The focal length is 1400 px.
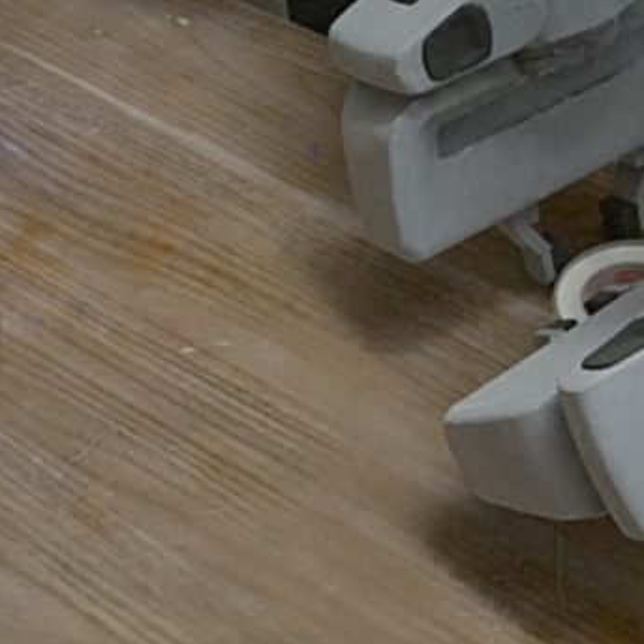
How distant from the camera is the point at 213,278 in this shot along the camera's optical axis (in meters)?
0.70

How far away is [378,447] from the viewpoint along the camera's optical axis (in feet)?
2.01

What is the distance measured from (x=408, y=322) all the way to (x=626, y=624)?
0.19 m

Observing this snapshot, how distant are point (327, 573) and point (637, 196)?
0.769 ft

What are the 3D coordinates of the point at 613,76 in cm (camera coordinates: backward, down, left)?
(-61.8, -10.7, -12.7)

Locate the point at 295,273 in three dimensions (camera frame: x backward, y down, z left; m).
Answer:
(-0.696, -0.024, 0.013)

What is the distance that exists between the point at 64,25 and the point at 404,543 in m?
0.45

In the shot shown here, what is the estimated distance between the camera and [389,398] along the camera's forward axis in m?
0.63

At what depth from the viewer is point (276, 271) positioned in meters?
0.70

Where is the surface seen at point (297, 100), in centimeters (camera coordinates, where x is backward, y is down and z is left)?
(-79.1, -12.3, 1.3)

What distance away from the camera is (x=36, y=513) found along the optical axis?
24.15 inches

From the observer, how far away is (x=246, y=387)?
2.126 feet

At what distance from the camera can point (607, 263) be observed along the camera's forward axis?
2.077 ft

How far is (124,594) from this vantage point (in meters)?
0.58

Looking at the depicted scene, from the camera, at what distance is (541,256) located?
644 millimetres
